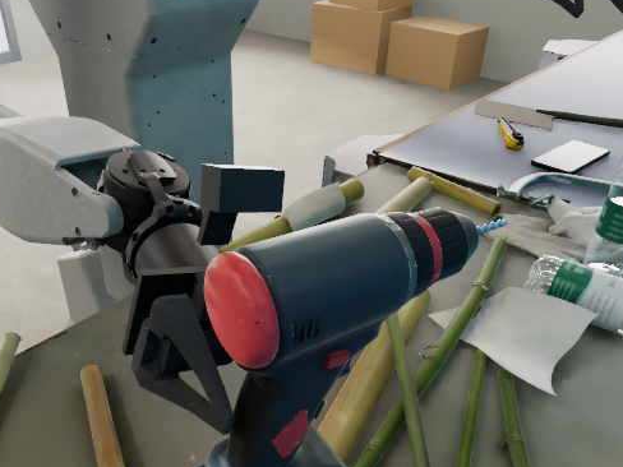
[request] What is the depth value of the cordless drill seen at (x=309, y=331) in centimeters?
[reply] 27.0 cm from the camera.
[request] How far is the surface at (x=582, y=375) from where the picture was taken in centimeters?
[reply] Looks like 66.9 cm.
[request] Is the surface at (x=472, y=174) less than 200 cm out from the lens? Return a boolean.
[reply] True
